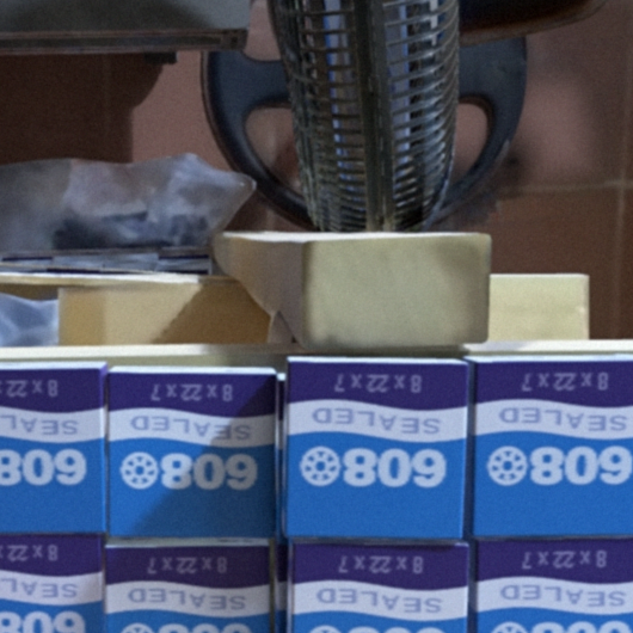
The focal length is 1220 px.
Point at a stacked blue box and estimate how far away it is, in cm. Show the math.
Location: (398, 480)
Opposite edges: (283, 446), (465, 450)
Span in pixels = √((465 - 283)² + (450 - 446)²) = 182 px
Real span ≈ 3.6 cm
Distance = focal length × real span / span in pixels = 1220 × 3.6 / 182 = 24.1 cm
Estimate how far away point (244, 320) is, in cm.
57.6
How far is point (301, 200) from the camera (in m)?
1.731
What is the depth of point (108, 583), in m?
0.261
